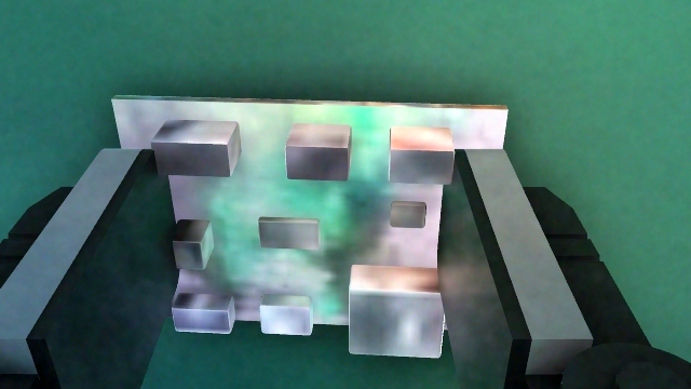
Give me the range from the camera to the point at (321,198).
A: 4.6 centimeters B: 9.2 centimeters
B: 9.2 centimeters
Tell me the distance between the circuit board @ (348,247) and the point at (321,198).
0.9 centimeters.
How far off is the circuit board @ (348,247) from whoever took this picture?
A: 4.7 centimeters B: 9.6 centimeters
B: 9.6 centimeters
